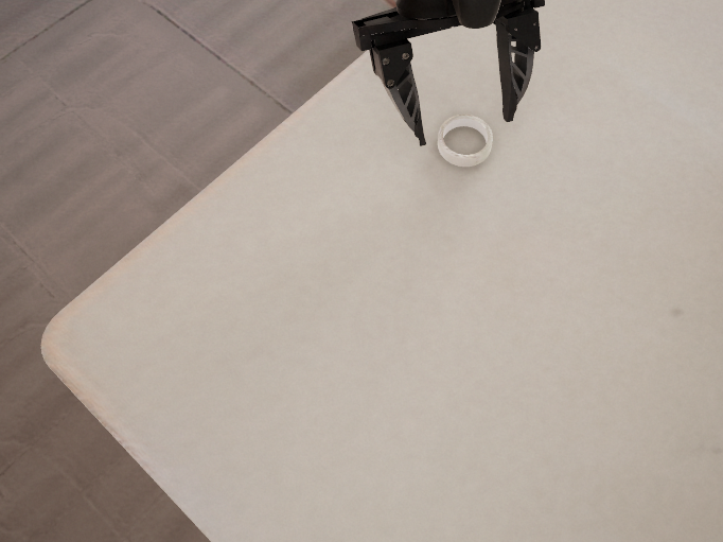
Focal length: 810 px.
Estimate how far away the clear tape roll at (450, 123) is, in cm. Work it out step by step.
Actual size ≈ 4.5 cm
Edges: (438, 140), (492, 140)
Size in the image = 492 − 438 = 54 px
Distance from the camera = focal length × actual size / size in the image = 810 × 4.5 / 54 = 67.5 cm
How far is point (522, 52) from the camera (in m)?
0.628
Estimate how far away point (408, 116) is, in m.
0.623
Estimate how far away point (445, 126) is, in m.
0.675
